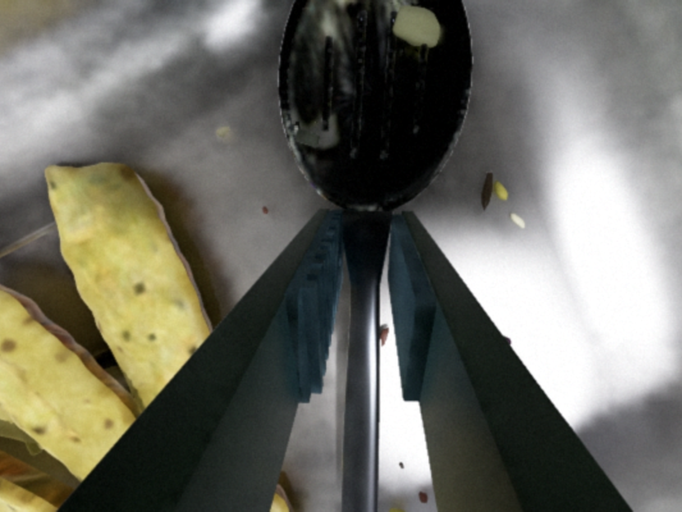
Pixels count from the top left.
depth to the yellow speckled strip located at 131,274 ... 4.5 inches
range to the slotted spoon located at 362,72 ... 3.3 inches
measured distance the yellow speckled strip located at 131,274 to point 581,456 ... 5.6 inches
camera distance difference point 91,144 vs point 147,30 ... 0.8 inches
point 353,39 compared to point 3,241, nearer ... Point 353,39
range offset point 60,149 behind point 312,231 ... 2.2 inches
point 581,456 z-depth ... 0.7 inches
